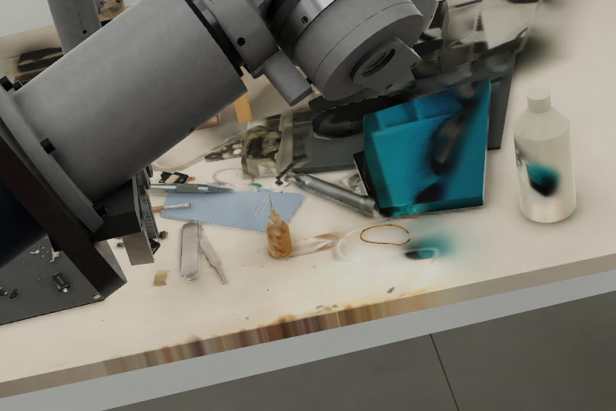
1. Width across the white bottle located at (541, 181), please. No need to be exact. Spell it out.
five centimetres
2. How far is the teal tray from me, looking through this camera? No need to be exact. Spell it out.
one hundred forty-five centimetres
